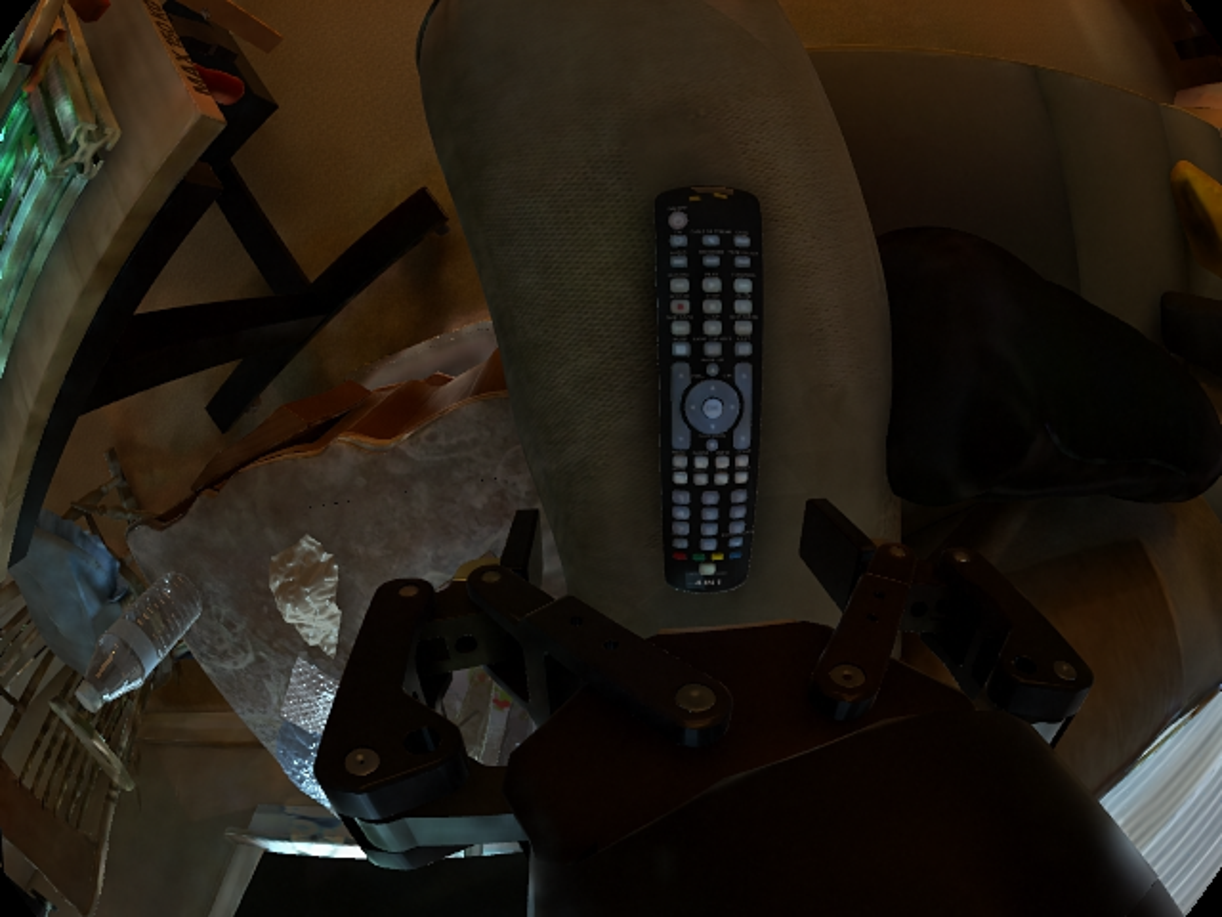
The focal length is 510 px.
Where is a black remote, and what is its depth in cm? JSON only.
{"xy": [720, 472], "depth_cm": 23.6}
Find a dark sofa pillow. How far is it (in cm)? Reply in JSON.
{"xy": [1114, 423], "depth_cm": 23.7}
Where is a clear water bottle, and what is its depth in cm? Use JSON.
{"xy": [176, 606], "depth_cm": 38.4}
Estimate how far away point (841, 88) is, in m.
0.42
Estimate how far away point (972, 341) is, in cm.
23.5
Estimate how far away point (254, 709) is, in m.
0.49
